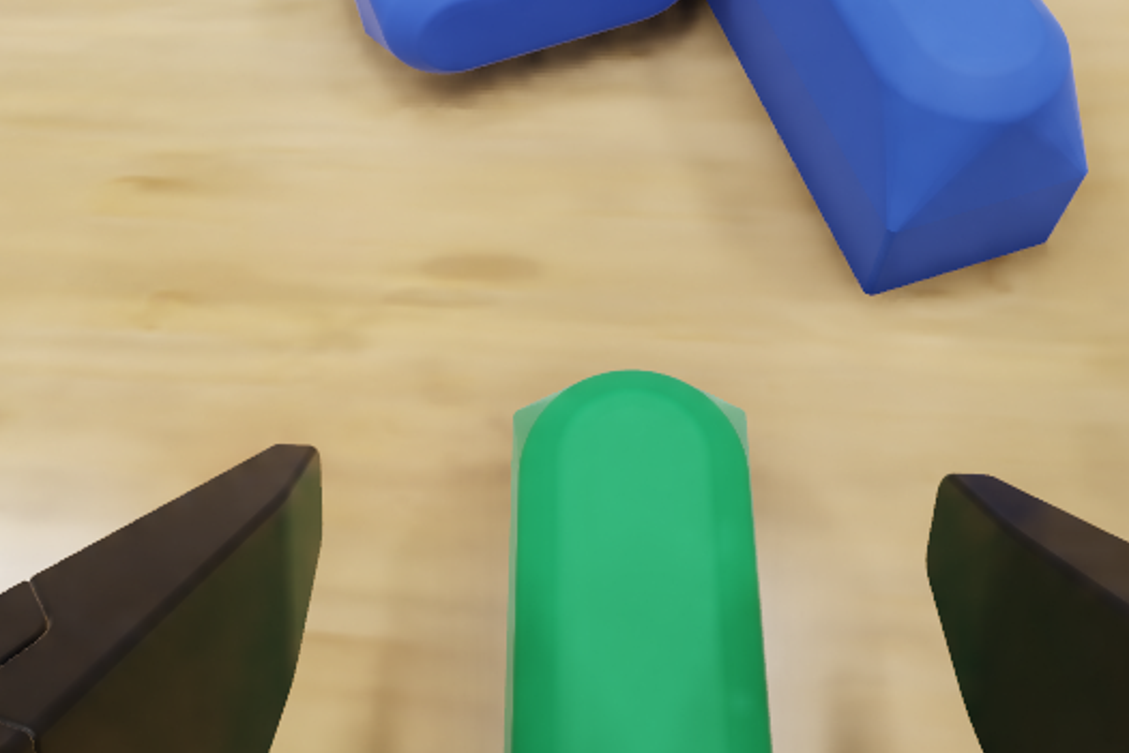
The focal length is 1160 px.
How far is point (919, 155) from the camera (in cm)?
16.2
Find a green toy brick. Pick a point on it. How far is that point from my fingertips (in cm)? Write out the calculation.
Where the fingertips would meet: at (622, 512), depth ≈ 10.9 cm
Green toy brick: at (653, 507), depth ≈ 13.0 cm
Forward = object depth − fingertip depth = 13.0 − 10.9 = 2.1 cm
Right of the fingertips ≈ 0.6 cm
Down from the fingertips ≈ 0.3 cm
Straight-line distance = √(forward² + right² + down²) = √(2.1² + 0.6² + 0.3²) = 2.2 cm
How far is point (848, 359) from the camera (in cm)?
18.0
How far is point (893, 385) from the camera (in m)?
0.177
